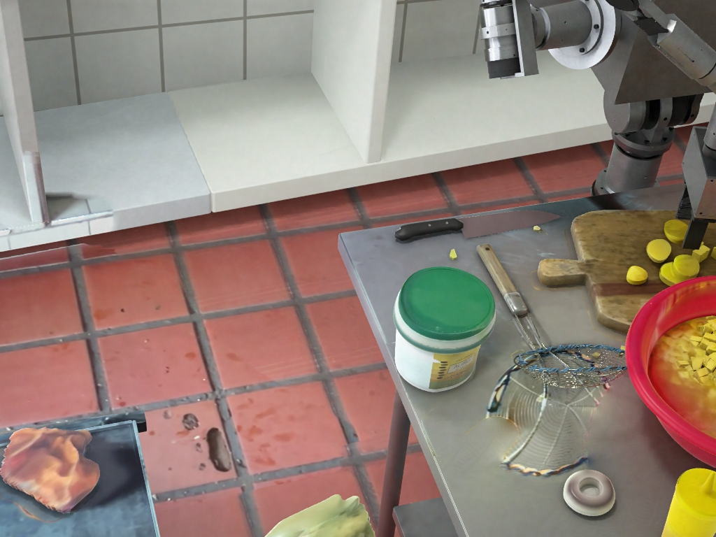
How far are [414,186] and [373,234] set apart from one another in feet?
4.99

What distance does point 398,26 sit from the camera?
3.78 meters

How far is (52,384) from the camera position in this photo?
3.01m

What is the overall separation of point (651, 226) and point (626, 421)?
0.45 metres

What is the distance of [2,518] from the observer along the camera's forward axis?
6.695ft

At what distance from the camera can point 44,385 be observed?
3.01m

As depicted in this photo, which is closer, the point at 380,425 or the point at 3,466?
the point at 3,466

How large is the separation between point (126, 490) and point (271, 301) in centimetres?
122.3

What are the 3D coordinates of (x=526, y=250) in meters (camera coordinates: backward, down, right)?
(-2.165, -0.031, 0.298)

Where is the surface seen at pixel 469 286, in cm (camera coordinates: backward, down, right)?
(-188.2, 2.7, 17.1)

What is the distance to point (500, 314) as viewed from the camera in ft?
6.70

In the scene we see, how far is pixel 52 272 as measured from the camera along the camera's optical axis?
10.826 ft

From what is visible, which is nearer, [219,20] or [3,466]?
[3,466]

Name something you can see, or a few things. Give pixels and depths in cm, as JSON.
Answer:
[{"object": "white tub", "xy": [445, 367], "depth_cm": 185.9}, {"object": "large kitchen knife", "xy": [490, 226], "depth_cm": 219.8}, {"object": "red plastic bowl", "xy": [687, 305], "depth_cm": 196.1}, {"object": "wire skimmer", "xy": [514, 308], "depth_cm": 203.5}, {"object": "orange rag", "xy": [47, 461], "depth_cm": 208.7}]

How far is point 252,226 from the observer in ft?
11.45

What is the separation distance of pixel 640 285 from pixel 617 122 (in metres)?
0.46

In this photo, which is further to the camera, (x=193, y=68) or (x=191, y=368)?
(x=193, y=68)

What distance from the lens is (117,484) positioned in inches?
82.90
